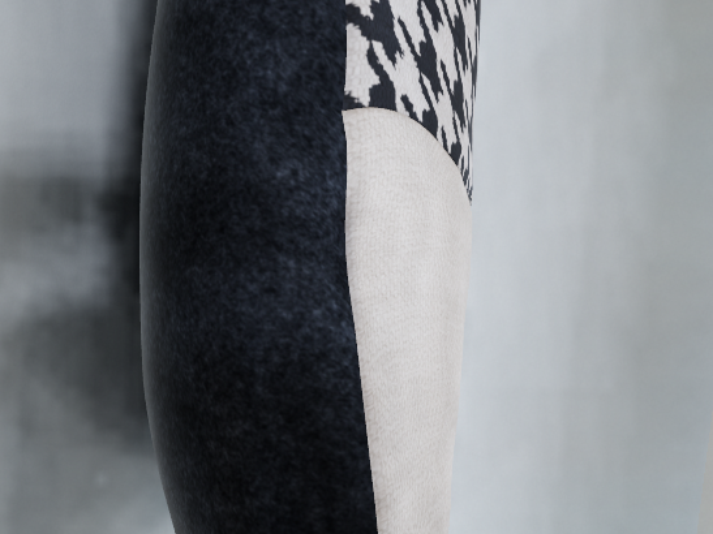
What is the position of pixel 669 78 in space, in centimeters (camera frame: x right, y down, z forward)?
(27.8, -16.7, 59.9)

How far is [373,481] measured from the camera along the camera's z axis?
131 mm

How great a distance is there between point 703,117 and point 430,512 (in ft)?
1.869

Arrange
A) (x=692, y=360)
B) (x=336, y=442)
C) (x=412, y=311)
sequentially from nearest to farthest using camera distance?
1. (x=336, y=442)
2. (x=412, y=311)
3. (x=692, y=360)

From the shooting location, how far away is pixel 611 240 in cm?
60.0

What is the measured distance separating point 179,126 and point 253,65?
23 millimetres

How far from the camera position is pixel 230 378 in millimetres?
132

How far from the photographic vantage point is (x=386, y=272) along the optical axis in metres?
0.150

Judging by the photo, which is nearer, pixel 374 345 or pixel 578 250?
pixel 374 345

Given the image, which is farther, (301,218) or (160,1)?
(160,1)

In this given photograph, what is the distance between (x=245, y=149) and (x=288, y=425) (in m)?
0.061

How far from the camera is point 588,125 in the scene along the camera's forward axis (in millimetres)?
600

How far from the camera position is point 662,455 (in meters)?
0.599

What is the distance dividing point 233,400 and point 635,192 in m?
0.554

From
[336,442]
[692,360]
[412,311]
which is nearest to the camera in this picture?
[336,442]

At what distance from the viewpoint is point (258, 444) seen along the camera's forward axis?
0.422 ft

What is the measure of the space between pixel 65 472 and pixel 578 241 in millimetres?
510

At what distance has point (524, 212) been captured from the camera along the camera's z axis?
1.973ft

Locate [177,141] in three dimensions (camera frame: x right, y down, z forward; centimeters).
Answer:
(-4.2, -3.0, 14.7)

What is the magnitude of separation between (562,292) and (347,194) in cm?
49.6

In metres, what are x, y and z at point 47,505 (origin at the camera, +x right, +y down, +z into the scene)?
(-0.098, 0.076, 0.187)

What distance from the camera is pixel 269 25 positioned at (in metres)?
0.140

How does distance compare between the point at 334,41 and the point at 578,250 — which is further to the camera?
the point at 578,250
